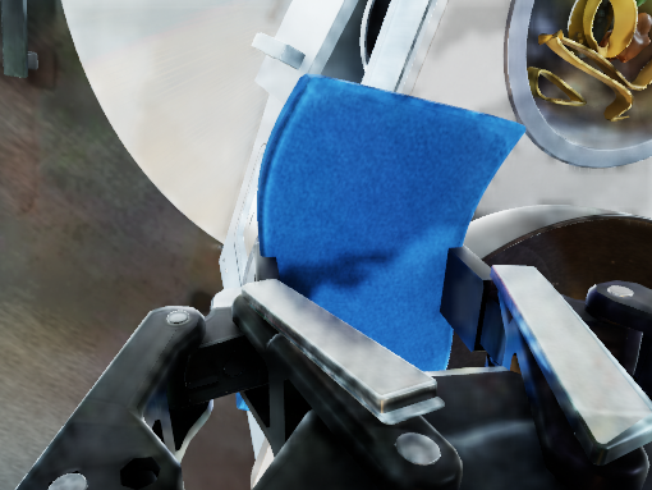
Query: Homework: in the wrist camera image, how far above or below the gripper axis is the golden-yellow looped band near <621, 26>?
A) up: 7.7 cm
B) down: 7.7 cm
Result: A) up: 7.7 cm
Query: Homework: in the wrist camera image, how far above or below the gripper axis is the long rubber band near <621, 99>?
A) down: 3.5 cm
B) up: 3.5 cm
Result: B) up: 3.5 cm
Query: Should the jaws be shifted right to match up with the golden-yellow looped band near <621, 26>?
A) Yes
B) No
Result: A) Yes
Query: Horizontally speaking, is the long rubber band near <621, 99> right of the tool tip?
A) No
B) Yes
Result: B) Yes
